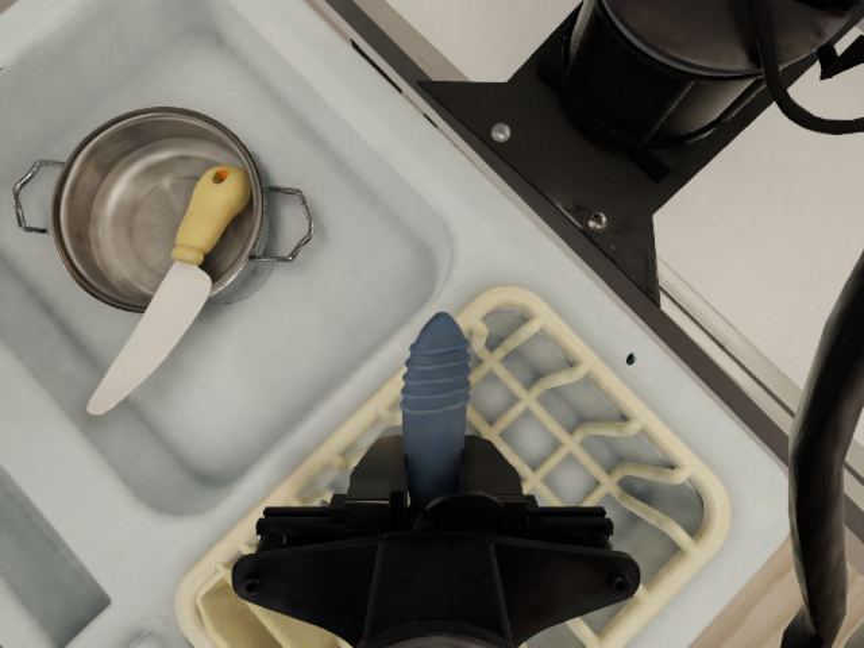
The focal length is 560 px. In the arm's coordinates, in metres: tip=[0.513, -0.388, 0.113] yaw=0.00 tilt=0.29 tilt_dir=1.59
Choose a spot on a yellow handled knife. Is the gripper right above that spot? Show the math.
Yellow handled knife: at (169, 326)
Where the gripper would land: (435, 451)
Error right in the picture ~ -0.117 m
Error up in the picture ~ 0.057 m
Picture right, in the arm's axes = (cos(yaw), sin(yaw)) = (cos(0.00), sin(0.00)) = (1.000, 0.000)
Picture up, in the arm's axes = (-sin(yaw), cos(yaw)) = (0.000, 1.000)
Move = error right * picture right + error up * picture up = -0.117 * (1.000, 0.000) + 0.057 * (0.000, 1.000) = (-0.117, 0.057) m
New position = tip + move = (0.513, -0.388) + (-0.117, 0.057) = (0.396, -0.331) m
Length of the move = sqrt((-0.117)**2 + 0.057**2) = 0.130 m
Lined up (within 0.02 m)? 0.130 >= 0.02, so no
